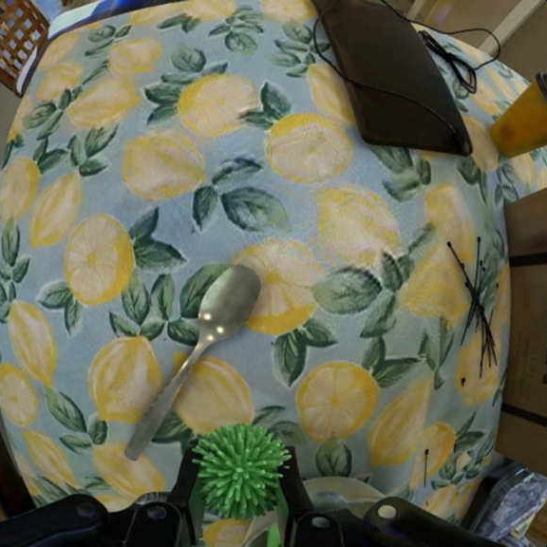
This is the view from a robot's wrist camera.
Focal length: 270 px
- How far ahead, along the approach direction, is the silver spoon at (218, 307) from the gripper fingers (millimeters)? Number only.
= 110
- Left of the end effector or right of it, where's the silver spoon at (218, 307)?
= left
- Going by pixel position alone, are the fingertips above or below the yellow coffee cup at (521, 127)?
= below
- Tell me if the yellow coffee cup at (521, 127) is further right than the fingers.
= yes
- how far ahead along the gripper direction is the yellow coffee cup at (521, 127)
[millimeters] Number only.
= 65
